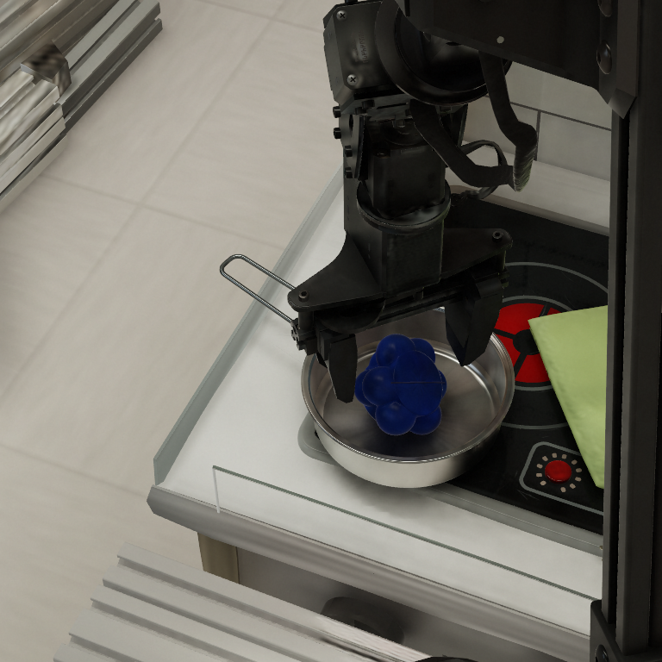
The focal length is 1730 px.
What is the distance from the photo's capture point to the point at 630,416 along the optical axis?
1.392ft

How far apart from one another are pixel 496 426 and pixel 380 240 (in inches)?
4.66

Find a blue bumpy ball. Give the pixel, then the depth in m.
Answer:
(410, 399), 0.788 m

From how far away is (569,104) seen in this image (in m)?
0.90

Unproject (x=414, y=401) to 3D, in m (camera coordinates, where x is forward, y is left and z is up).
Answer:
(0.789, -0.038, -0.032)

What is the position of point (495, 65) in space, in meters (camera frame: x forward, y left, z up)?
(0.518, -0.049, 0.080)

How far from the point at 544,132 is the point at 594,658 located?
47.3 centimetres

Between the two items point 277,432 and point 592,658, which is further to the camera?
point 277,432

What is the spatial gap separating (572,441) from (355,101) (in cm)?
27.5

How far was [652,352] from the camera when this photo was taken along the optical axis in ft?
1.36

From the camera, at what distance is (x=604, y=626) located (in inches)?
18.83

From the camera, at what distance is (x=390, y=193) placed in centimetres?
69.0

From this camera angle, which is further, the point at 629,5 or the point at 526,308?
the point at 526,308

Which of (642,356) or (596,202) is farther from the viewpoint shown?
(596,202)

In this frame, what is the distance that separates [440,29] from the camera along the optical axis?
38.3cm

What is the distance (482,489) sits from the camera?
0.79 meters

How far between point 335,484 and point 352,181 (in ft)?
0.51

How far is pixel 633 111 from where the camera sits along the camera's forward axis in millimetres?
382
